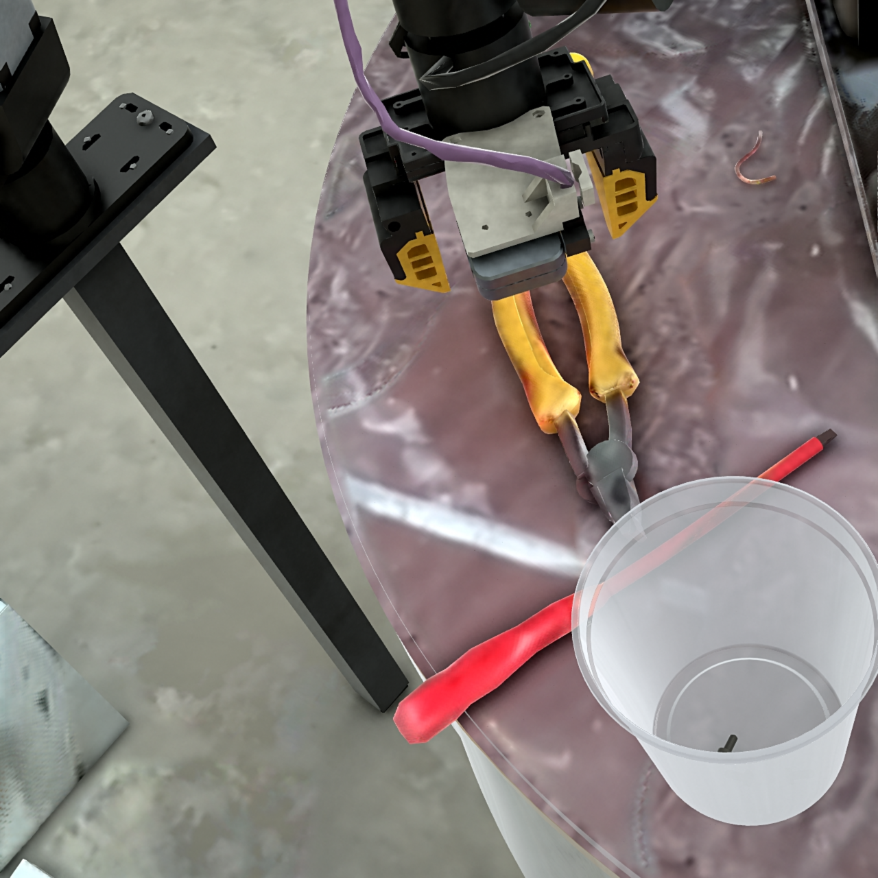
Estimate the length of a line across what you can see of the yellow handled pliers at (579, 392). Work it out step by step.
Real span ~ 5.5 cm
Opposite edges: (533, 412), (633, 369)
Apparent span = sqrt((633 - 533)**2 + (412 - 369)**2) = 109 px
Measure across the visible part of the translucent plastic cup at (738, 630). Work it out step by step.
Real span ~ 12.7 cm
Opposite edges: (634, 507), (844, 754)
Apparent span = sqrt((844 - 634)**2 + (754 - 507)**2) = 324 px
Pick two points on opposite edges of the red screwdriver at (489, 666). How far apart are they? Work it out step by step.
Real span ~ 2.1 cm
Opposite edges: (474, 646), (502, 682)
Apparent span = sqrt((502 - 474)**2 + (682 - 646)**2) = 46 px
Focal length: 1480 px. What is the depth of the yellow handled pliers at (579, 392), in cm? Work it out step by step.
Depth = focal length * real span / apparent span = 1480 * 5.5 / 109 = 74.7 cm
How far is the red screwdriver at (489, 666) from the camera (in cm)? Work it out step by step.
Depth = focal length * real span / apparent span = 1480 * 2.1 / 46 = 67.6 cm
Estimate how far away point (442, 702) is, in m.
0.680
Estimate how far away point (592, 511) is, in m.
0.739
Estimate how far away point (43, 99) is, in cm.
83.0
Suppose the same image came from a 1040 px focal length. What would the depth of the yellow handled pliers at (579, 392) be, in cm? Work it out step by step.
Depth = focal length * real span / apparent span = 1040 * 5.5 / 109 = 52.5 cm
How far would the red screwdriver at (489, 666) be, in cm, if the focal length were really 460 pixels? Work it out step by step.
Depth = focal length * real span / apparent span = 460 * 2.1 / 46 = 21.0 cm
